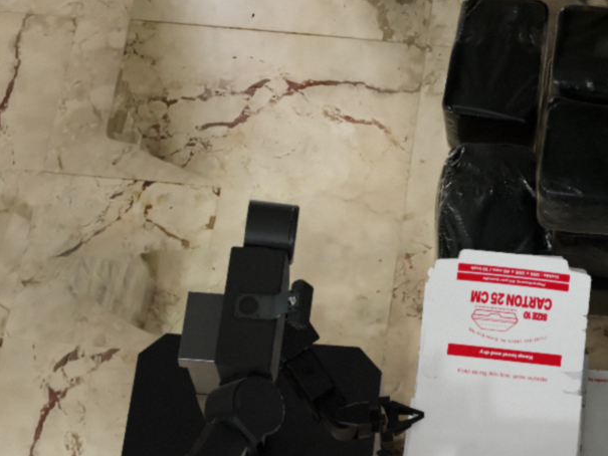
How far from the camera would you say the small black wrapped pack at (489,66) is, in m? Answer in a sentence.
=> It's about 5.15 m away.
Camera distance of the point at (245,245), in m? Tell me briefly.
=> Estimated at 3.98 m.
camera to the point at (186,403) distance pls
[m] Tell me briefly.
=> Close to 4.76 m.
Please report the distance between the lens and the point at (429,351). [m] Tell me briefly.
=> Roughly 4.39 m.
please estimate depth for the point at (563,219)
[m] Tell me briefly.
=> About 4.57 m from the camera.
Find the distance between the point at (249,277) and the camera. [m] Answer in a sentence.
=> That's 3.92 m.
